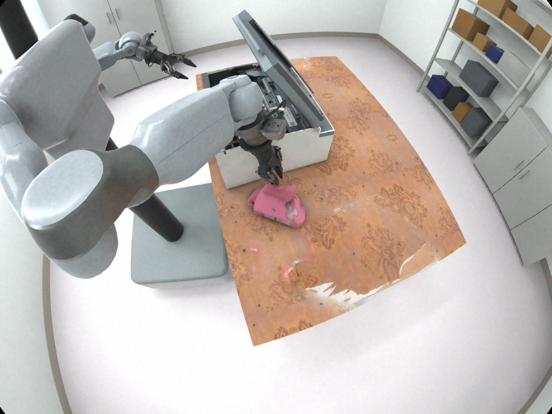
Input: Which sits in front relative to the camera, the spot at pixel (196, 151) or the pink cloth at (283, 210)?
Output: the spot at pixel (196, 151)
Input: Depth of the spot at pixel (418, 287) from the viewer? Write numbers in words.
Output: one thousand three hundred twenty-one millimetres
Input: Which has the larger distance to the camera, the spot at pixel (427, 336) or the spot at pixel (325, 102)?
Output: the spot at pixel (427, 336)
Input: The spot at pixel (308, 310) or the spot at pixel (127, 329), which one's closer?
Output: the spot at pixel (308, 310)
